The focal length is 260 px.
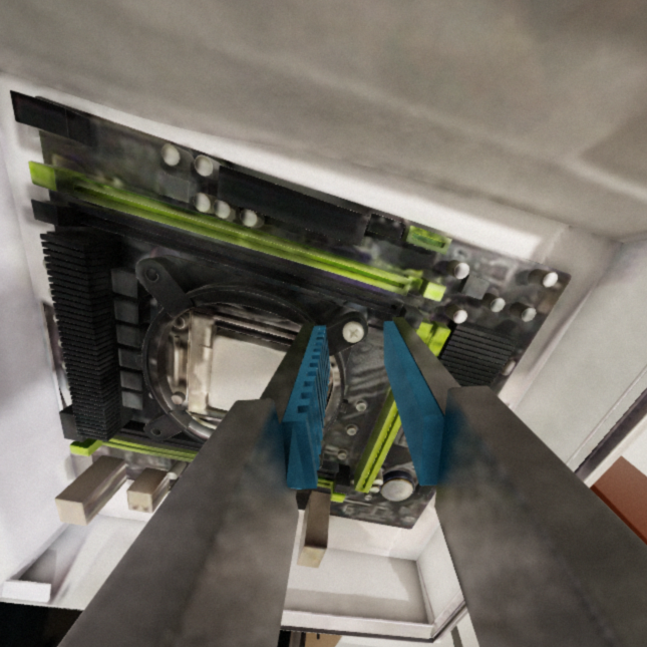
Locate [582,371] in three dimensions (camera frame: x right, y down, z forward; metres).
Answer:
(0.114, 0.023, 0.098)

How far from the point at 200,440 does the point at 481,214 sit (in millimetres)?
166

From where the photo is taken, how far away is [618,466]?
942 millimetres

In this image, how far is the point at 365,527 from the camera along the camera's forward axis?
0.168m

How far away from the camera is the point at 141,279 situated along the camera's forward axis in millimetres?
106

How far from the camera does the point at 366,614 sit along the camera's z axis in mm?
147

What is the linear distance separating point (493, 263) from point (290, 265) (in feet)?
0.278

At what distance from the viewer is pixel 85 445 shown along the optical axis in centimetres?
13.8

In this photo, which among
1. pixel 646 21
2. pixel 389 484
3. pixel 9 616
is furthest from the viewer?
pixel 9 616

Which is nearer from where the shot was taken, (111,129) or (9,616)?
(111,129)

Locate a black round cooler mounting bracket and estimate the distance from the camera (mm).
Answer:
(177, 300), 108 mm

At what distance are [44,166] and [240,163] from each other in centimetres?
6.0

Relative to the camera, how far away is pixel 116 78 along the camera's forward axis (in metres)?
0.088

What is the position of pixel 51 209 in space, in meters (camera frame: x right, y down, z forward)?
(-0.089, -0.036, 0.102)

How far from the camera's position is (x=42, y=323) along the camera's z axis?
13.7cm

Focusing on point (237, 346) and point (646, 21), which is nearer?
point (646, 21)

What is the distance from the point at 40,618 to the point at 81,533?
8.5cm

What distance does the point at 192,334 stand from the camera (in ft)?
0.386
